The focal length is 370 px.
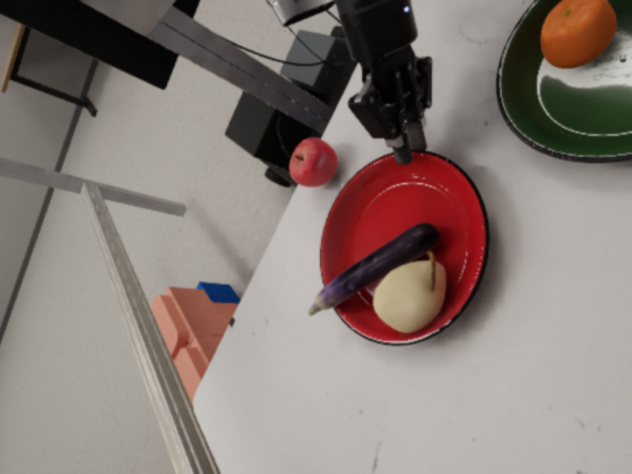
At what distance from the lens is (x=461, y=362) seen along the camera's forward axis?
40.7cm

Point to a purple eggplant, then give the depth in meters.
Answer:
(357, 279), 0.468 meters

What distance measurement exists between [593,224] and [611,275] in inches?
2.00

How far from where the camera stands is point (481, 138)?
437mm

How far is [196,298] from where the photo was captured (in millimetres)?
1513

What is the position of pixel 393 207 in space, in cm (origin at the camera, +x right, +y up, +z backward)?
(10.6, 4.1, -50.5)

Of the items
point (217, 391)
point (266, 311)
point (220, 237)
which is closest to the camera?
point (266, 311)

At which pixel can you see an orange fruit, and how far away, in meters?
(566, 21), 0.337 meters

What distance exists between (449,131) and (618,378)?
0.320m

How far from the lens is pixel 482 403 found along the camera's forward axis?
0.384m

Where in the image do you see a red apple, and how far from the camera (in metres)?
(308, 171), 0.564 metres

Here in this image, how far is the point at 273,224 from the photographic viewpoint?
62.88 inches

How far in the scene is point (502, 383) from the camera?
1.224ft

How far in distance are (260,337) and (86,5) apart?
2.416 ft

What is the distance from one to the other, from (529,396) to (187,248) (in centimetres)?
197.3

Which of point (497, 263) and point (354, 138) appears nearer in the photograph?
point (497, 263)

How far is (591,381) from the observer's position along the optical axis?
12.61 inches

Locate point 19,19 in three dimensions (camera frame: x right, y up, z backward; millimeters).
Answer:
(-548, 405, -737)

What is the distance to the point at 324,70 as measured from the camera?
1.229 meters

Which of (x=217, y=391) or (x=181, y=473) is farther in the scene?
(x=181, y=473)
